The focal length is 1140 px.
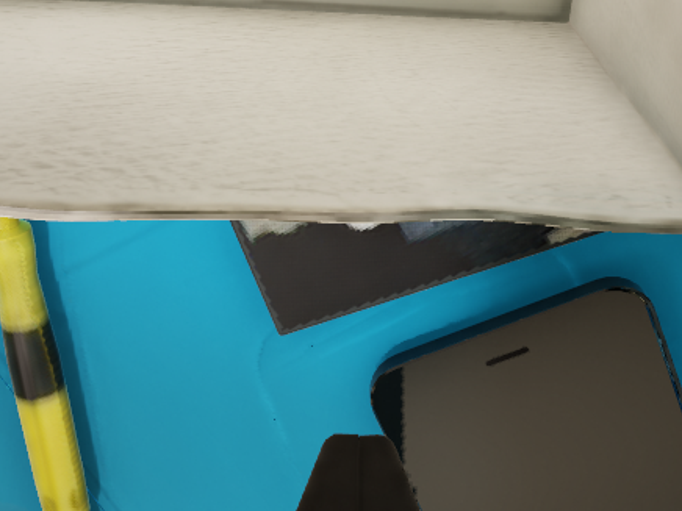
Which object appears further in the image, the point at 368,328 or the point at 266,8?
the point at 368,328

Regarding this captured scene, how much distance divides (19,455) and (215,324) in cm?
5.8

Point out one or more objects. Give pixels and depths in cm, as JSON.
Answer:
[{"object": "black phone", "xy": [662, 339], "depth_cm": 25.4}, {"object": "yellow screwdriver", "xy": [25, 289], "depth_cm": 23.9}]

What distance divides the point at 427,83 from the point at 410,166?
0.116ft

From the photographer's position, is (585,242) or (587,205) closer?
(587,205)

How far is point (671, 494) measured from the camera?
10.68 inches

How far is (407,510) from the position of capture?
10.3 cm

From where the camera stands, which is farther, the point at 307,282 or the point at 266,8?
the point at 307,282

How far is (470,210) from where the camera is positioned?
14.2 cm

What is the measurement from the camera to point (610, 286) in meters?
0.248

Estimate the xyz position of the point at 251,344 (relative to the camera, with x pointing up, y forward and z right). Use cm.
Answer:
(-2.0, 26.0, -2.0)

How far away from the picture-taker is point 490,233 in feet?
0.801

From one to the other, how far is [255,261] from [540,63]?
0.079m

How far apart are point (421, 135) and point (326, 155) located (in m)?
0.017

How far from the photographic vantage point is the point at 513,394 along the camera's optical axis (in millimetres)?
257

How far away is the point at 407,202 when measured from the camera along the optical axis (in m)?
0.144

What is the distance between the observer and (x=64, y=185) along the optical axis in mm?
144

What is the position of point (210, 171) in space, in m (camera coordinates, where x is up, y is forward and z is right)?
(0.011, 0.149, -0.017)
